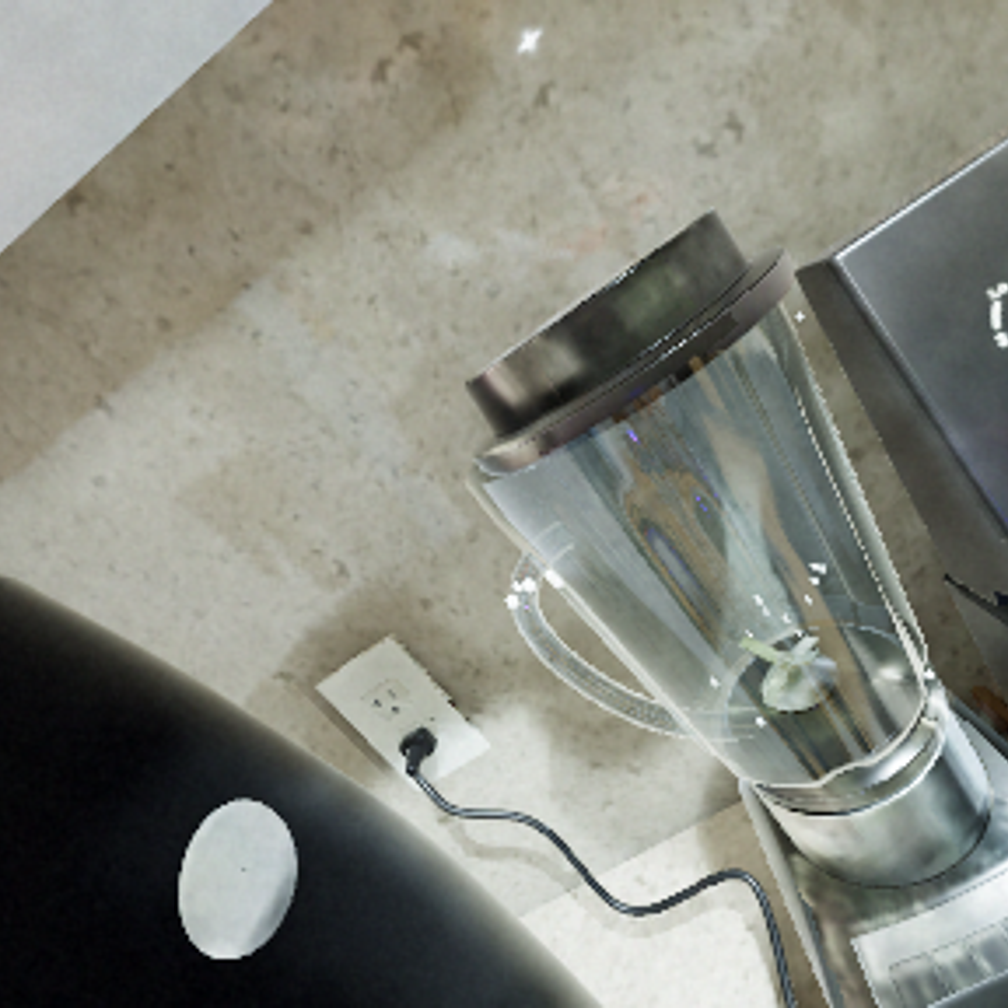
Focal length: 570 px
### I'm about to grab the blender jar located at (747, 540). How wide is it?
14.4 centimetres

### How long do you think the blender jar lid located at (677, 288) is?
13.6 centimetres

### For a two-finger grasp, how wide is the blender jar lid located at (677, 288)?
3.6 centimetres

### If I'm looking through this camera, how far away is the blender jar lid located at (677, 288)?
17.9 centimetres

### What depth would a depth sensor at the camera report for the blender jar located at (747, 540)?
18.8 centimetres

